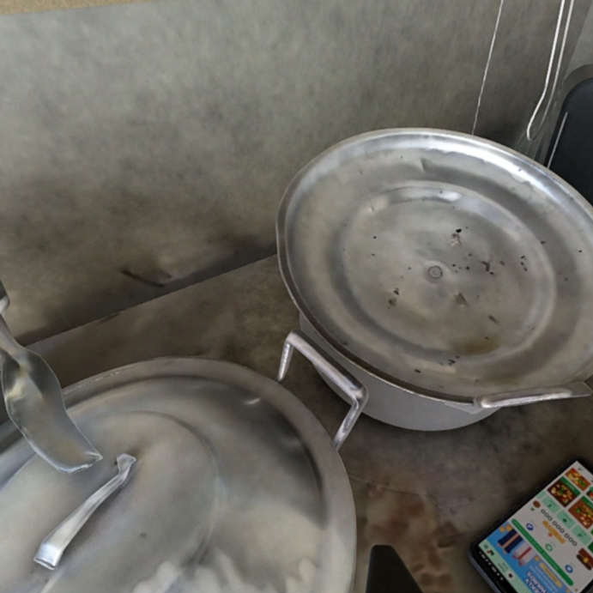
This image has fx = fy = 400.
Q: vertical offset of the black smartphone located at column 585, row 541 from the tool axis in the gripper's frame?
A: Down 21.4 cm.
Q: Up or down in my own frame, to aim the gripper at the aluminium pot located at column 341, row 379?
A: Down.
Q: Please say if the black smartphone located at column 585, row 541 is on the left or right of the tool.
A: right
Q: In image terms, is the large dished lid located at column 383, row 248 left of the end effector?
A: No.
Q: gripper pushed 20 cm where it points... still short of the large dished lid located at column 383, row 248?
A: Yes.
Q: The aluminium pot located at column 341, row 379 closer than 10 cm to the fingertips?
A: No.
